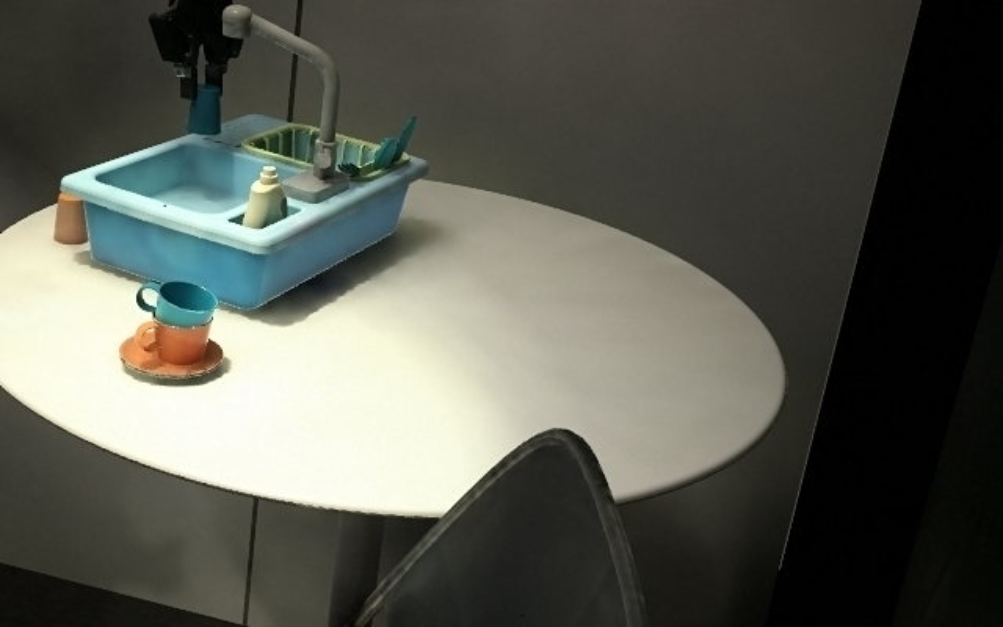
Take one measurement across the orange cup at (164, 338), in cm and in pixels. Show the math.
True span ≈ 6.9 cm
Opposite edges: (134, 336), (206, 342)
Apparent span = √((206 − 134)² + (342 − 336)²) = 72 px
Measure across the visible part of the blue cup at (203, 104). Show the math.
True span ≈ 5.8 cm
Opposite edges: (203, 84), (203, 134)
Apparent span = 134 − 84 = 50 px
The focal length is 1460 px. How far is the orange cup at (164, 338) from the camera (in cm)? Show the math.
Depth = focal length × true span ÷ apparent span = 1460 × 6.9 ÷ 72 = 139.9 cm
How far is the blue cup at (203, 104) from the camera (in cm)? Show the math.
Depth = focal length × true span ÷ apparent span = 1460 × 5.8 ÷ 50 = 169.4 cm
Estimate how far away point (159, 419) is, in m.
1.328
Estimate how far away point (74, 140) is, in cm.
253.5
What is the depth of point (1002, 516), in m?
1.865
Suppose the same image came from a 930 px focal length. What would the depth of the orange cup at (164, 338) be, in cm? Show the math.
Depth = focal length × true span ÷ apparent span = 930 × 6.9 ÷ 72 = 89.1 cm
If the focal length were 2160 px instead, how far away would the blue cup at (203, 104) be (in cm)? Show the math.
Depth = focal length × true span ÷ apparent span = 2160 × 5.8 ÷ 50 = 250.6 cm
